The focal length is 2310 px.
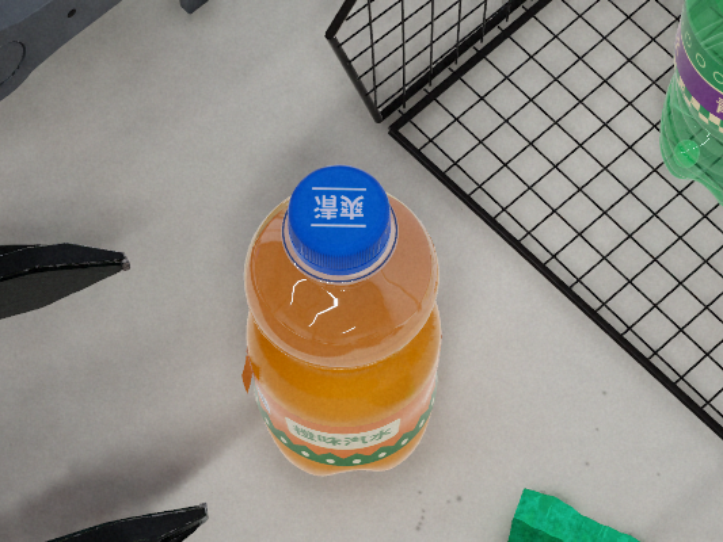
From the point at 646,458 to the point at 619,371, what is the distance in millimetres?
32

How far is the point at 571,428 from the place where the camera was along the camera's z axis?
777 millimetres

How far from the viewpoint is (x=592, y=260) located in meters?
0.803

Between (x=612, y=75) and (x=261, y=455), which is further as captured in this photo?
(x=612, y=75)

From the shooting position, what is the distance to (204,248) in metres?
0.806

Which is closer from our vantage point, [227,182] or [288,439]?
[288,439]

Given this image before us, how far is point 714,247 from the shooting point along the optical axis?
2.640 ft

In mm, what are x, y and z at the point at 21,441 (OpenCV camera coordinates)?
(-115, 57, 777)

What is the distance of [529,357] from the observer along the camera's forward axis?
0.788m

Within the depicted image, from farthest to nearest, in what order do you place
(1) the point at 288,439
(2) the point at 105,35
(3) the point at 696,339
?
(2) the point at 105,35 → (3) the point at 696,339 → (1) the point at 288,439

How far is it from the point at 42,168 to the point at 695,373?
24.0cm

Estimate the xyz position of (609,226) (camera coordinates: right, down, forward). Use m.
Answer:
(0.087, -0.015, 0.808)

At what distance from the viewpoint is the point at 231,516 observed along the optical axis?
0.765 meters

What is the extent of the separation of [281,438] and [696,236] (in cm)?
16.9

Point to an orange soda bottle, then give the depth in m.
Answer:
[333, 390], 0.694 m

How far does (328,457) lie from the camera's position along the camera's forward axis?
0.738m

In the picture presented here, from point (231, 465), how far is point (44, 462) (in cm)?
6.3

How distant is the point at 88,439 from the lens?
30.58 inches
